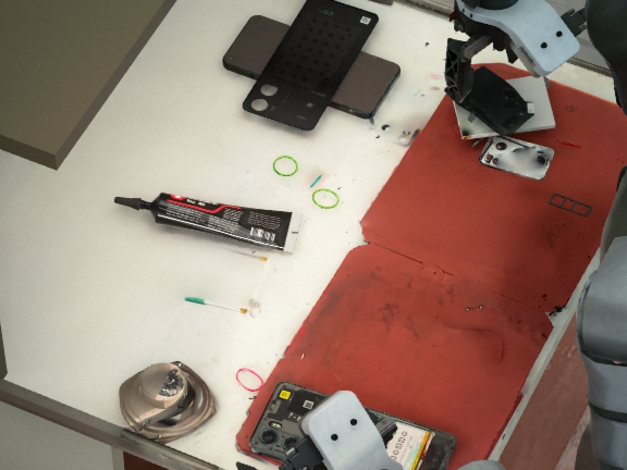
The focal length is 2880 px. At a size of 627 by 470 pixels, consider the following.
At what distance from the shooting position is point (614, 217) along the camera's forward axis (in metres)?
2.251

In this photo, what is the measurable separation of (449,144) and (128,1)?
0.514 m

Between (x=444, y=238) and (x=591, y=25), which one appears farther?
(x=444, y=238)

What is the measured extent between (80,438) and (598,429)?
50.6cm

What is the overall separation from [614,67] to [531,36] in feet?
1.288

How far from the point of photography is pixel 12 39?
2.213 metres

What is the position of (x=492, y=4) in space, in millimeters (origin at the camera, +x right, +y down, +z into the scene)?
(158, -203, 2540)

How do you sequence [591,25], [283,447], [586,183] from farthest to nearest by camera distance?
[586,183] > [283,447] > [591,25]

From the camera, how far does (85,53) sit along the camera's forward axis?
86.73 inches

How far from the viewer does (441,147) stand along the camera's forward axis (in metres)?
2.663

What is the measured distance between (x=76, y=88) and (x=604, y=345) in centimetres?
44.6

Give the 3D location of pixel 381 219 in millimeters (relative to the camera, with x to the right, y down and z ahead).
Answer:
(62, -14, 2609)

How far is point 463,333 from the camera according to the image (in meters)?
2.527

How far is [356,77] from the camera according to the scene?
2710mm

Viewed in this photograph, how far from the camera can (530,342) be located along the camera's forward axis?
2.520 m

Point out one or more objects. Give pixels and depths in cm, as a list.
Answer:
- black flat sheet (512, 109): 265.8 cm
- off-white rectangular slab (527, 87): 268.0 cm
- black smartphone (367, 74): 271.3 cm
- black phone back panel (311, 61): 272.2 cm

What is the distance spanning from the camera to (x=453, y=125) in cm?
268.0
